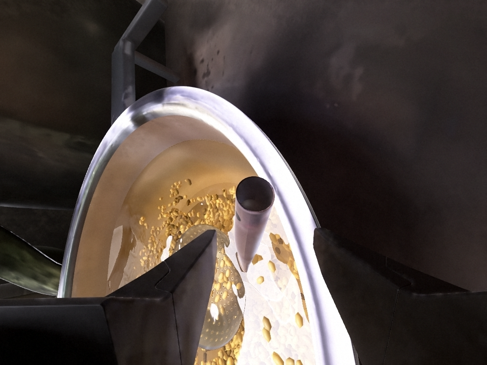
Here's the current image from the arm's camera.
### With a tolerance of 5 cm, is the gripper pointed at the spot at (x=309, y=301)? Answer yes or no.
No.

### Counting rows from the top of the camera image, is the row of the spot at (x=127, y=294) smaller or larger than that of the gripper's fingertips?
Larger.

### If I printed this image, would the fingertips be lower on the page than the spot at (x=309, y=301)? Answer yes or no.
No.

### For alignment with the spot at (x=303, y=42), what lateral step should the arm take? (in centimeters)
10.3 cm right.

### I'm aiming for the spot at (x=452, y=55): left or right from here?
Right.

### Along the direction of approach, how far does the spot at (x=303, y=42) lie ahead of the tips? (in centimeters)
Approximately 38.8 cm.

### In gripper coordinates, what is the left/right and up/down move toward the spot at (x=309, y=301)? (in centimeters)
3.7 cm right / 6.9 cm down.

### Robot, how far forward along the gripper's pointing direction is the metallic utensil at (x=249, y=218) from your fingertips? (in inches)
Approximately 1.0 in.

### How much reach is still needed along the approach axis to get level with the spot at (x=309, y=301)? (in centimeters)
Approximately 3.4 cm.

